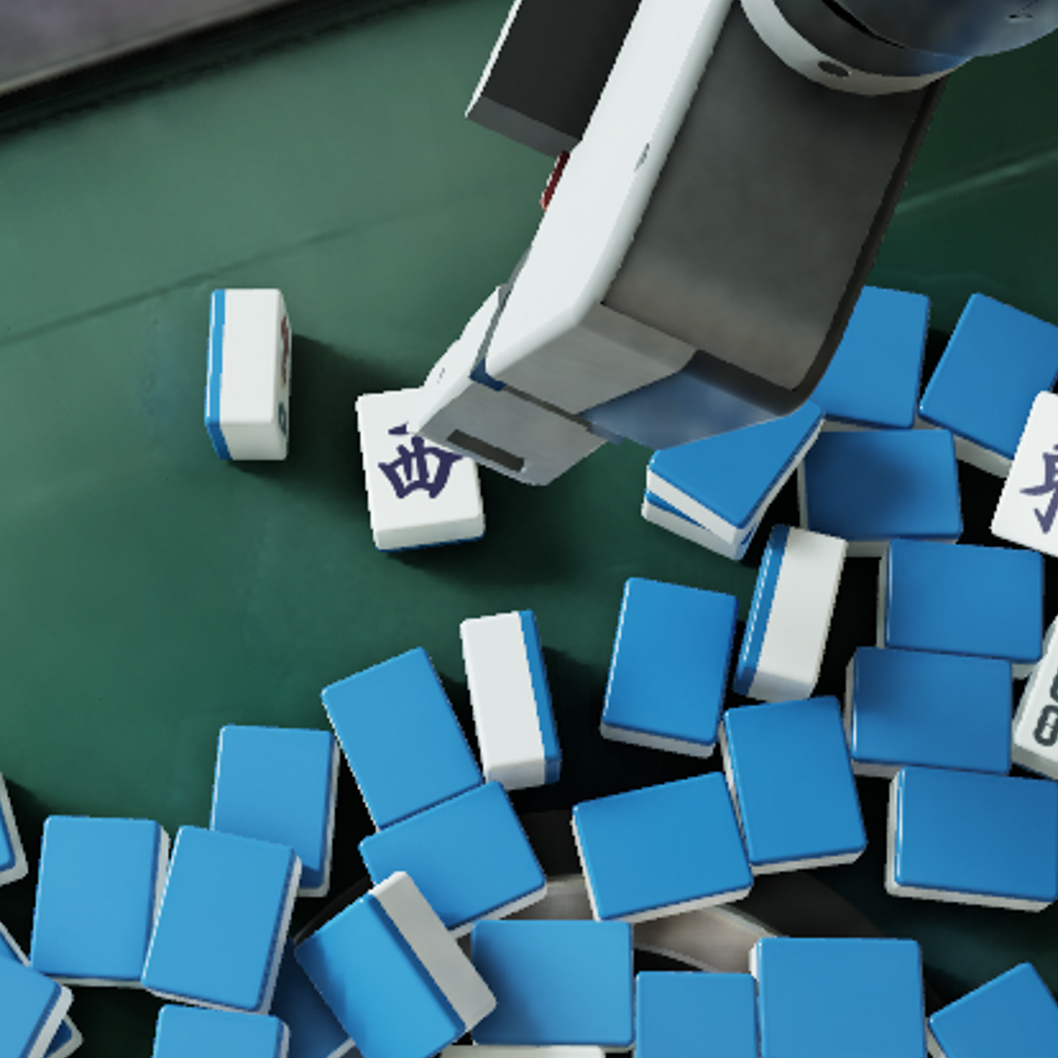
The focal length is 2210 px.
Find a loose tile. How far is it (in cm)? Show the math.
Position in the image: (655, 673)
Endpoints: (655, 748), (684, 588)
Span in pixels = sqrt((684 - 655)^2 + (748 - 588)^2) = 163 px
Actual span: about 4.8 cm
Distance from the camera = focal length * actual span / span in pixels = 2210 * 4.8 / 163 = 65.1 cm
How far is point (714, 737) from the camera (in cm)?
64.1
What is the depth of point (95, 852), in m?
0.640
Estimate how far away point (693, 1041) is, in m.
0.611
